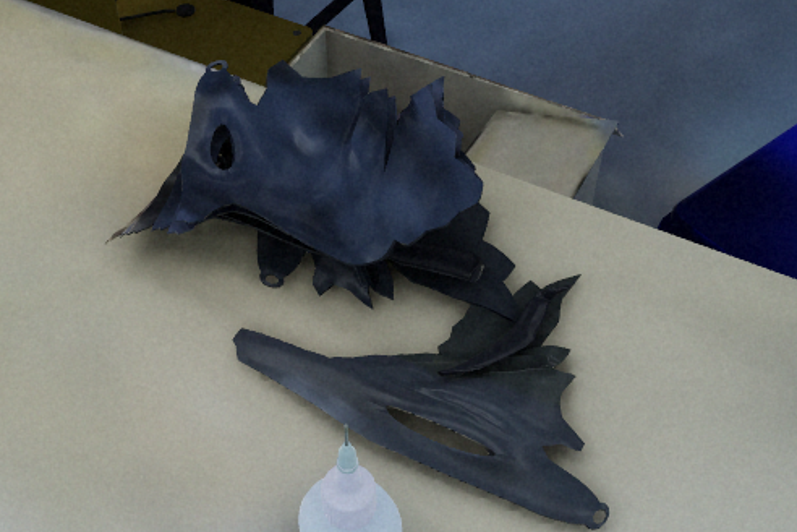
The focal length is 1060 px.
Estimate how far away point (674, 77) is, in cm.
179.9
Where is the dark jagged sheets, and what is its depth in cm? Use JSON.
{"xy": [339, 195], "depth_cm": 54.8}
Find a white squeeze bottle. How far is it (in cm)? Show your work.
Position in the image: (345, 516)
Endpoints: (298, 519), (401, 519)
Apparent size = 401 − 298 = 103 px
Real size ≈ 4.2 cm
Depth = focal length × real size ÷ apparent size = 1060 × 4.2 ÷ 103 = 43.2 cm
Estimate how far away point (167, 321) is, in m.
0.565
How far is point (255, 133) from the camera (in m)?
0.576
